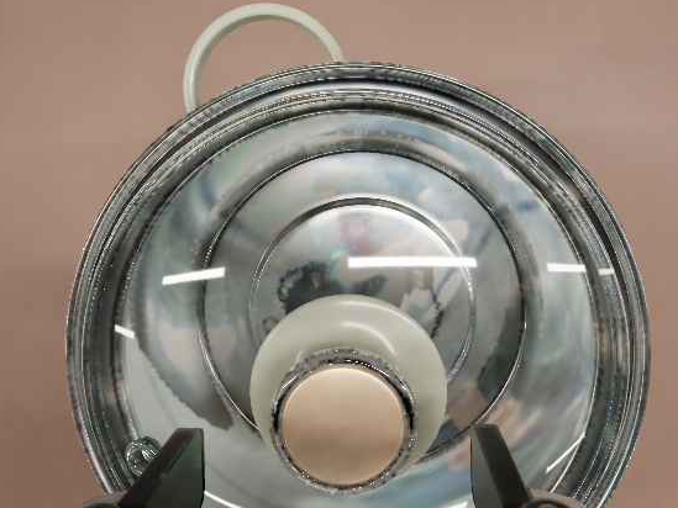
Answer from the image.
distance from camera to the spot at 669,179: 326 mm
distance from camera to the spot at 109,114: 351 mm
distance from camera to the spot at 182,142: 216 mm
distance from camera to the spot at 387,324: 180 mm
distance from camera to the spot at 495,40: 325 mm
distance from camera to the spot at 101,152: 355 mm
